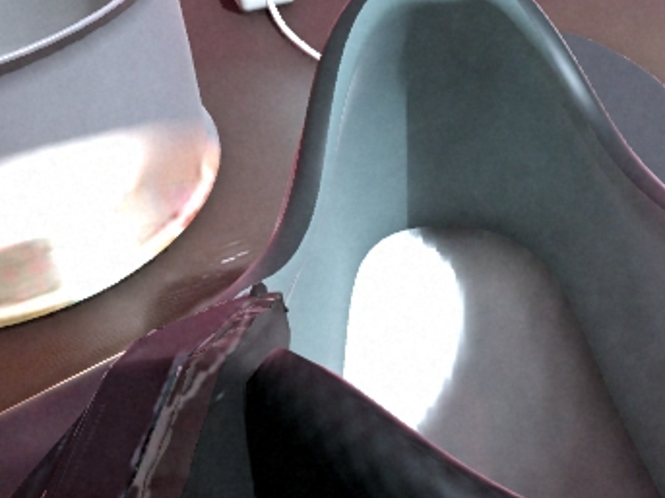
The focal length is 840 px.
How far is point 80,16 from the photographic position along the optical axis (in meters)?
0.401

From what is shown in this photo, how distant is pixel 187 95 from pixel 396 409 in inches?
6.73

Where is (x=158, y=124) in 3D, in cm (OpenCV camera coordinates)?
(-6.0, -4.3, 30.6)

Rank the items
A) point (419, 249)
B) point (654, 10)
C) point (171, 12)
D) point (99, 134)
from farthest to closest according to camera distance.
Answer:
1. point (654, 10)
2. point (171, 12)
3. point (99, 134)
4. point (419, 249)

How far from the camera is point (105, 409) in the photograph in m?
0.073

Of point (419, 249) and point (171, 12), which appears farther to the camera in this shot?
point (171, 12)

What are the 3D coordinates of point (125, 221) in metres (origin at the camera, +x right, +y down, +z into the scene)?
(-0.072, -0.009, 0.309)

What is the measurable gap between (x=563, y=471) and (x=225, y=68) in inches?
11.37

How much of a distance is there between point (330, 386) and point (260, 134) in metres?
0.310

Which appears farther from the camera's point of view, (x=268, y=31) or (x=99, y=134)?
(x=268, y=31)

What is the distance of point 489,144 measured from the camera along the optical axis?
8.57 inches

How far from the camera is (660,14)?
423 mm

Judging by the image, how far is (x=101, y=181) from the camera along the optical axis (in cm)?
29.3

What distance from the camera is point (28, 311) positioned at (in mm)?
305

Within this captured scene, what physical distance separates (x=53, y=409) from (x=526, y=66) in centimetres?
17.4

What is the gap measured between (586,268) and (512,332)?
26 millimetres

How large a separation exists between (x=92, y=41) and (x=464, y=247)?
130mm

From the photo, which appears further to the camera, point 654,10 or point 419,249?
point 654,10

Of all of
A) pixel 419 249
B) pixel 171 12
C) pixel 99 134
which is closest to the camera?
pixel 419 249

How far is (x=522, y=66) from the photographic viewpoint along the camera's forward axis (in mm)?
191

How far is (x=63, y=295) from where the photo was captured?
308mm

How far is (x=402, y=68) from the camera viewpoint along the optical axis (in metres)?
0.201

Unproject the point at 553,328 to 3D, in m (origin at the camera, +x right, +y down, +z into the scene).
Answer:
(0.056, 0.020, 0.209)
